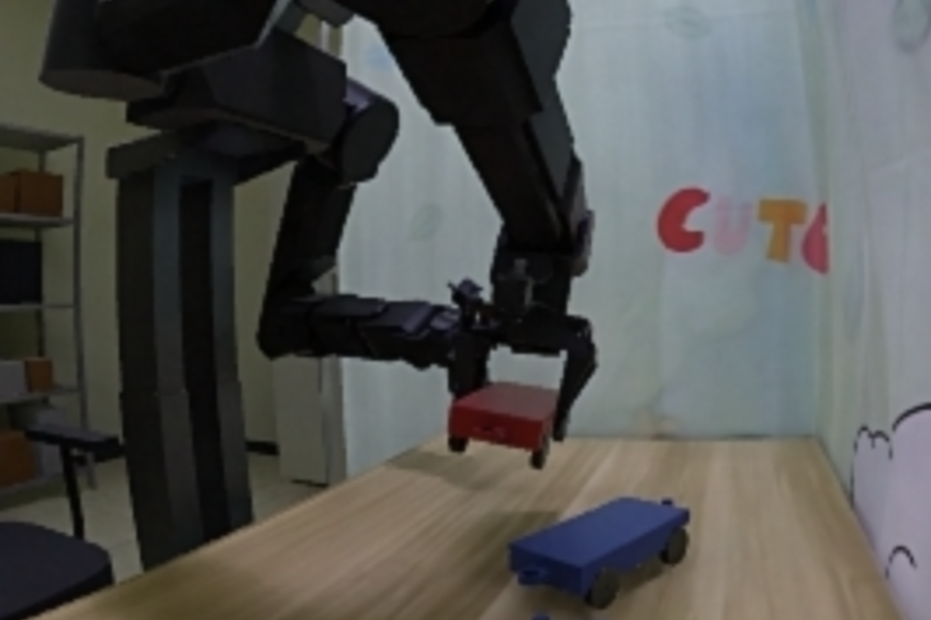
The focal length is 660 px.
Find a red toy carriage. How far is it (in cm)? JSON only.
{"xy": [502, 422], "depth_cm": 48.4}
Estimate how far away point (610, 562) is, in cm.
44.9
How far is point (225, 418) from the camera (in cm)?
73.3
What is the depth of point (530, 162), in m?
0.438
